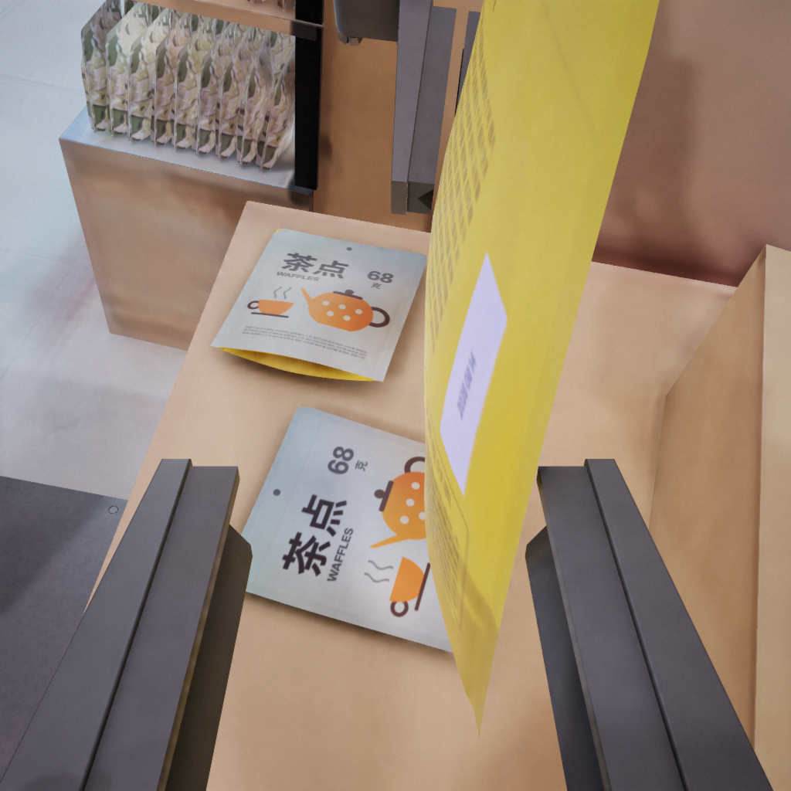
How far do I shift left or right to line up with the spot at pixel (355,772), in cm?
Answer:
2.3 cm left
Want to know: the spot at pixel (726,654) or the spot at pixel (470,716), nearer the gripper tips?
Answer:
The spot at pixel (726,654)
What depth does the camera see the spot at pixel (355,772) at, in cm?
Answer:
About 46.9 cm
